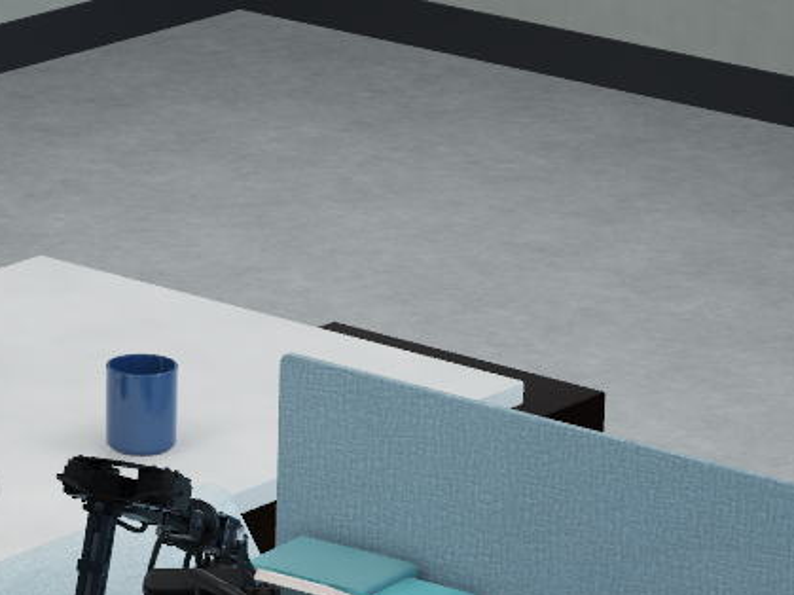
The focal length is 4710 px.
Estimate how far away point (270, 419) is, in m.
5.316
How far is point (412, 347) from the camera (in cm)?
582.2
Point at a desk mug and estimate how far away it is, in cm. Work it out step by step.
Position in the image: (146, 385)
Endpoints: (106, 405), (177, 405)
Size in the image = 177 − 106 = 71 px
Physical size ≈ 7.9 cm
Depth = focal length × physical size ÷ size in the image = 4710 × 7.9 ÷ 71 = 524.1 cm
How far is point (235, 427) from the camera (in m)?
5.288
